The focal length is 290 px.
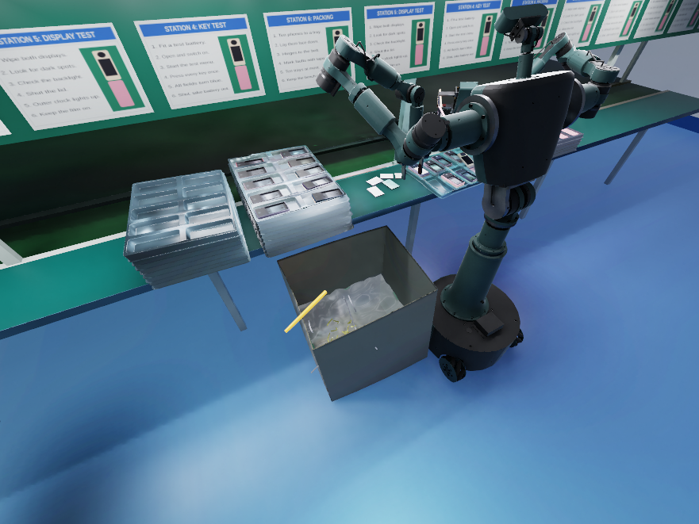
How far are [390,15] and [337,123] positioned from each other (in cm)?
86.9

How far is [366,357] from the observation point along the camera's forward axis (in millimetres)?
1259

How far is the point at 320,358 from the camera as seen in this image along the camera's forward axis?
106.8 cm

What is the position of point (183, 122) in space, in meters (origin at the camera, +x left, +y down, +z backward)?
(1.055, -0.890, -1.944)

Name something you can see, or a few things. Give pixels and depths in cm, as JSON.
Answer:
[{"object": "clear plastic tray", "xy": [435, 185], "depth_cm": 136.7}, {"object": "grey box", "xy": [352, 362], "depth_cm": 122.4}]

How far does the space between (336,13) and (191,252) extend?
91.2 centimetres

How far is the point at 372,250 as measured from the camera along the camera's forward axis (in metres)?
1.537

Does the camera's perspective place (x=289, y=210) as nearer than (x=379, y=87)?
Yes

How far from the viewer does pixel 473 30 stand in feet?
3.972

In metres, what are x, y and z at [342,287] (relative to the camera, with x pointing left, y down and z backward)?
(0.035, 0.145, -1.642)

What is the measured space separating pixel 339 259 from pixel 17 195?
4.831 feet

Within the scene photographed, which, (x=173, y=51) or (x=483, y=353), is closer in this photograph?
(x=173, y=51)

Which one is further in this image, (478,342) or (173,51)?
(478,342)

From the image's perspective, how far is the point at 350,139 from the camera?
1.730 m

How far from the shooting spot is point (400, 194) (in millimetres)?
1322

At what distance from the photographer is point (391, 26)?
3.529ft

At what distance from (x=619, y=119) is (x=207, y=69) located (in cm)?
242.3

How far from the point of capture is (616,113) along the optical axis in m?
1.932
